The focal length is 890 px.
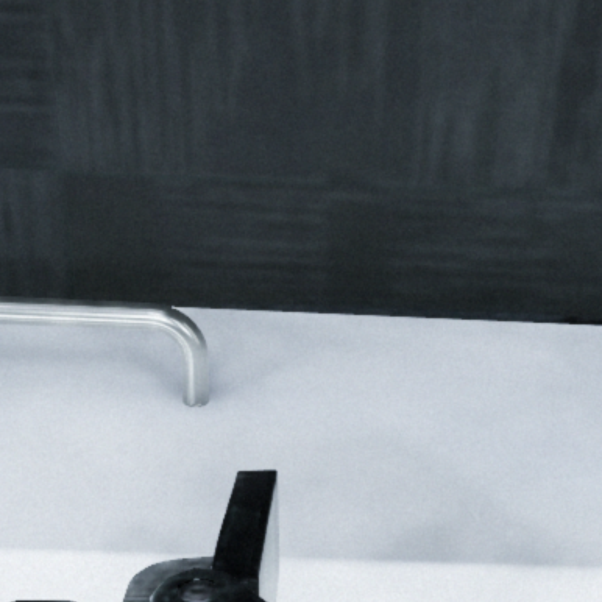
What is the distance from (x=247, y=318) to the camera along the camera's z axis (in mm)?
315

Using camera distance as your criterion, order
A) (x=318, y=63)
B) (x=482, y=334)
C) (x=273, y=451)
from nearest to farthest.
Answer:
(x=273, y=451)
(x=482, y=334)
(x=318, y=63)

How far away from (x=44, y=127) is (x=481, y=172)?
0.406 m

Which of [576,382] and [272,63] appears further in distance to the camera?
[272,63]

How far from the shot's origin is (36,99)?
2.739 feet

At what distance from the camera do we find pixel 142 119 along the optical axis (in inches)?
33.00

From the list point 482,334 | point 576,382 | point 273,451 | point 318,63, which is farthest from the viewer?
point 318,63

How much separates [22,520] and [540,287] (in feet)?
2.463

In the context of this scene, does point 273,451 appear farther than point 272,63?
No

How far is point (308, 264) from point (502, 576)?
702mm

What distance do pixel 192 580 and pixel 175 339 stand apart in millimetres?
139

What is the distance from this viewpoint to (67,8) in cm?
80.4

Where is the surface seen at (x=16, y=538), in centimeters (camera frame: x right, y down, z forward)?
(-6.3, 5.3, 19.9)

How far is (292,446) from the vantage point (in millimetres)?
237

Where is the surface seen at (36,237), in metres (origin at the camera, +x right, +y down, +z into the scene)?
(-0.254, -0.060, 0.886)

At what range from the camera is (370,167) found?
84.8 centimetres

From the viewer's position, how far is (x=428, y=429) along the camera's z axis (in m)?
0.247

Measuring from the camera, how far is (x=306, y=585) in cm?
19.5

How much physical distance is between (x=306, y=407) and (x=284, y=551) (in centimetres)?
6.6

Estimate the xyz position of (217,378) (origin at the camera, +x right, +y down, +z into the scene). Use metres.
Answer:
(-0.025, 0.024, 0.273)

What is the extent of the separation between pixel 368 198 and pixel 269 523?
0.740 m

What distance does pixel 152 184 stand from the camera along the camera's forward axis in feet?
2.827
